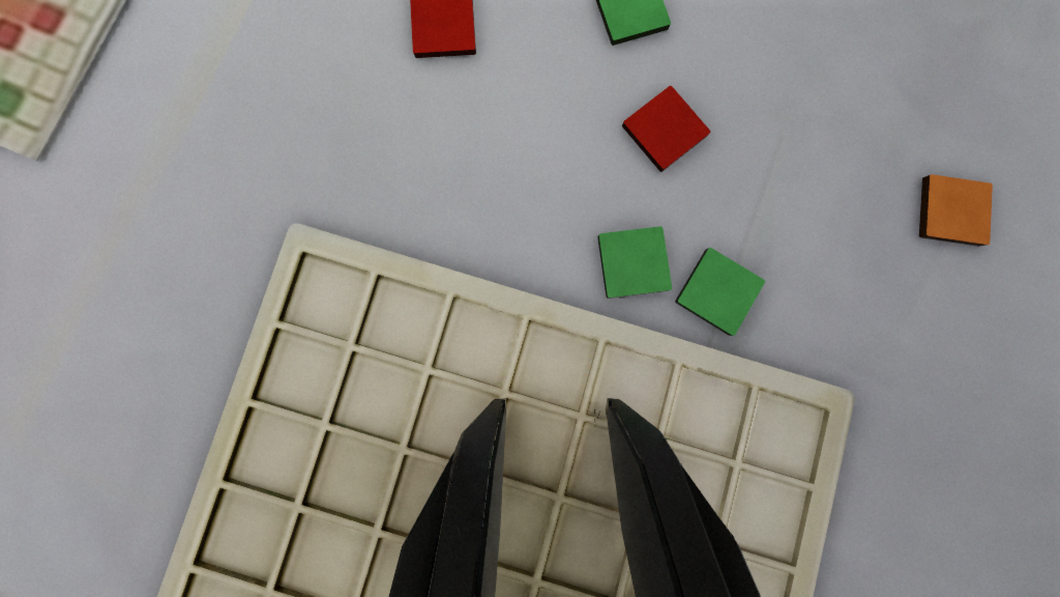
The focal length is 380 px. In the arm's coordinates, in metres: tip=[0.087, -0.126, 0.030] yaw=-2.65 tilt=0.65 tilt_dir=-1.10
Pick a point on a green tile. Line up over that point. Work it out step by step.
Green tile: at (643, 264)
Where the gripper would land: (549, 387)
Error right in the image ≈ 0.036 m
Error up in the image ≈ 0.046 m
Image right, in the arm's axes = (cos(yaw), sin(yaw)) = (cos(-2.65), sin(-2.65)) = (-0.882, -0.472)
Image up, in the arm's axes = (-sin(yaw), cos(yaw)) = (0.472, -0.882)
Move = error right × image right + error up × image up = 0.036 × (-0.882, -0.472) + 0.046 × (0.472, -0.882) = (-0.010, -0.058) m
New position = tip + move = (0.087, -0.126) + (-0.010, -0.058) = (0.077, -0.184) m
Length of the move = √((-0.010)² + (-0.058)²) = 0.059 m
Lined up before the move (within 0.02 m)? 0.059 ≥ 0.02, so no
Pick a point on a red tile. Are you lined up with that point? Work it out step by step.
Red tile: at (656, 132)
Where the gripper would land: (549, 387)
Error right in the image ≈ 0.042 m
Error up in the image ≈ 0.098 m
Image right, in the arm's axes = (cos(yaw), sin(yaw)) = (cos(-2.65), sin(-2.65)) = (-0.882, -0.472)
Image up, in the arm's axes = (-sin(yaw), cos(yaw)) = (0.472, -0.882)
Move = error right × image right + error up × image up = 0.042 × (-0.882, -0.472) + 0.098 × (0.472, -0.882) = (0.009, -0.106) m
New position = tip + move = (0.087, -0.126) + (0.009, -0.106) = (0.096, -0.232) m
Length of the move = √(0.009² + (-0.106)²) = 0.106 m
Lined up (within 0.02 m)? 0.106 ≥ 0.02, so no
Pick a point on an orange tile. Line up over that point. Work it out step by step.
Orange tile: at (962, 204)
Where the gripper would land: (549, 387)
Error right in the image ≈ 0.160 m
Error up in the image ≈ 0.068 m
Image right, in the arm's axes = (cos(yaw), sin(yaw)) = (cos(-2.65), sin(-2.65)) = (-0.882, -0.472)
Image up, in the arm's axes = (-sin(yaw), cos(yaw)) = (0.472, -0.882)
Move = error right × image right + error up × image up = 0.160 × (-0.882, -0.472) + 0.068 × (0.472, -0.882) = (-0.109, -0.135) m
New position = tip + move = (0.087, -0.126) + (-0.109, -0.135) = (-0.022, -0.261) m
Length of the move = √((-0.109)² + (-0.135)²) = 0.174 m
Lined up before the move (within 0.02 m)? 0.174 ≥ 0.02, so no
